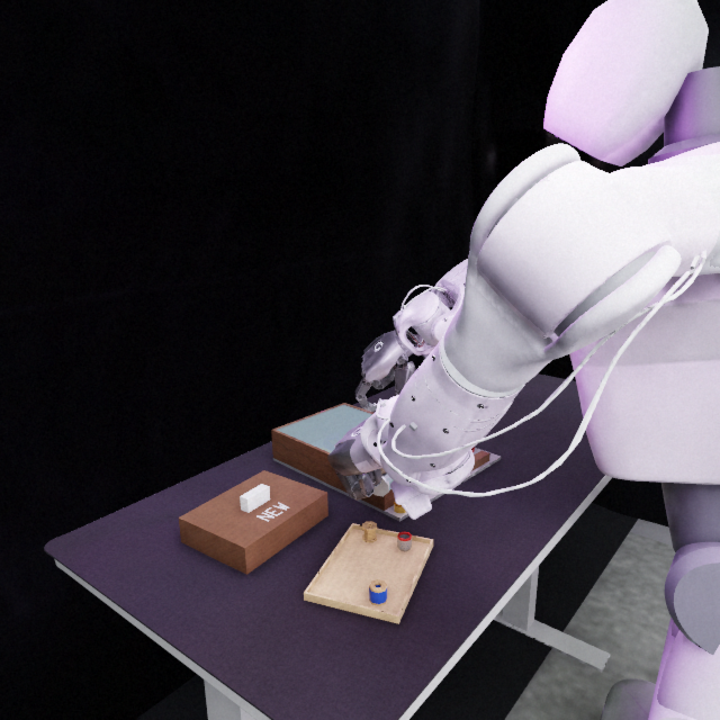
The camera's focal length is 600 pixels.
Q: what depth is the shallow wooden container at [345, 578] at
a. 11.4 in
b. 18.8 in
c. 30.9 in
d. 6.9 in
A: c. 30.9 in
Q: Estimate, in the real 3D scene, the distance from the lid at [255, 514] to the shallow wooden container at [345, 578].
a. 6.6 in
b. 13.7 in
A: a. 6.6 in
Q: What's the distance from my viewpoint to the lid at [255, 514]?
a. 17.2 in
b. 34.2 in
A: b. 34.2 in
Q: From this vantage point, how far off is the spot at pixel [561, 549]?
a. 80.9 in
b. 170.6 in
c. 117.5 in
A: a. 80.9 in
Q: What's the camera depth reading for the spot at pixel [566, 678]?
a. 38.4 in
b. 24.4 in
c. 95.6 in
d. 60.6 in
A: d. 60.6 in
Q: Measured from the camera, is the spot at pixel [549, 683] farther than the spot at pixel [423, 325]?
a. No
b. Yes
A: b. Yes
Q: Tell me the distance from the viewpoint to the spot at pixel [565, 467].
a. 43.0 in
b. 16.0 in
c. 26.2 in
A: a. 43.0 in
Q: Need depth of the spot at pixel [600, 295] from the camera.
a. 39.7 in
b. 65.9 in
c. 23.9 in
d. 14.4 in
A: d. 14.4 in
